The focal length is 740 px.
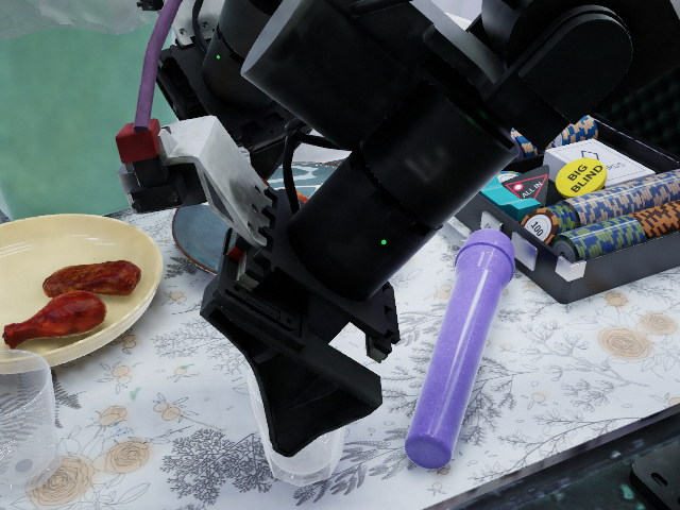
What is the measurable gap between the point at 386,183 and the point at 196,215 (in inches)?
15.20

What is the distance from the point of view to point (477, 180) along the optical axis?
0.331 m

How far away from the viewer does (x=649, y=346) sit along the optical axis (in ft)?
1.835

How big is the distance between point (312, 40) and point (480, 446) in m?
0.296

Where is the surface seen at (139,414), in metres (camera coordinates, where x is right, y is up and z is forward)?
(-0.135, -0.108, 0.502)

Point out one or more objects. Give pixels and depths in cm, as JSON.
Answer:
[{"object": "purple cylinder", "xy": [473, 318], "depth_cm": 53.3}, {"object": "red brown chicken drumstick", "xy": [44, 324], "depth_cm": 54.6}]

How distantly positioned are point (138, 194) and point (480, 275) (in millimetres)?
313

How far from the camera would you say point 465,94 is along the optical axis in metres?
0.328

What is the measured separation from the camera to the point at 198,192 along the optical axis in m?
0.350

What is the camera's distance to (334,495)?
1.463 feet

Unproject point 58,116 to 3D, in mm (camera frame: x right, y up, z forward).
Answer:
(-244, 120, 644)

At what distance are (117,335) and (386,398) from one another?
0.667 ft

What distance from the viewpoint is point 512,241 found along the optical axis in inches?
25.10

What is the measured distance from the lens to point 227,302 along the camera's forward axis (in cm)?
32.8

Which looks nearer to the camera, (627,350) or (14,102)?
(627,350)

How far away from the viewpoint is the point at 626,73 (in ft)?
0.968

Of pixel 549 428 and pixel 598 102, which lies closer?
pixel 598 102
